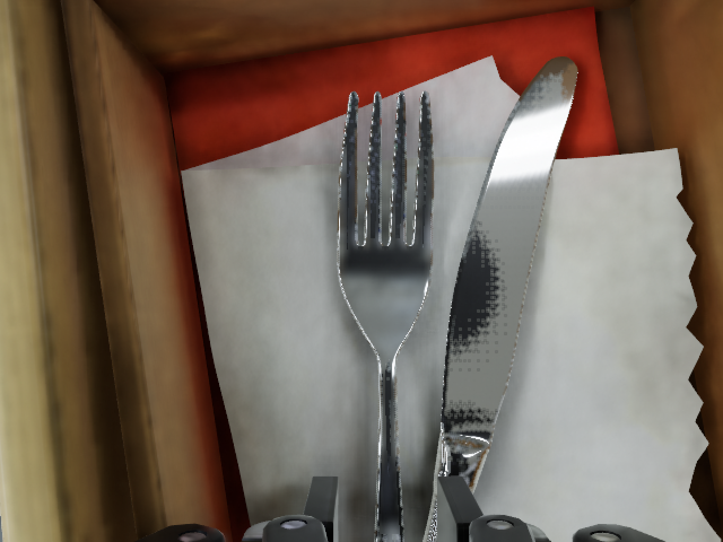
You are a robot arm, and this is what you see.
Between the silver knife at (551, 96) and the spot at (18, 127), the more distant from the lens is the silver knife at (551, 96).
The camera sees the silver fork at (381, 272) at a depth of 0.183 m.
The spot at (97, 343) sits 0.146 m from the camera.
By my estimate, the spot at (306, 328) is 0.185 m from the camera.
In camera coordinates, the spot at (360, 535) has a depth of 0.184 m.
The camera is separated from the spot at (150, 237) by 0.157 m.
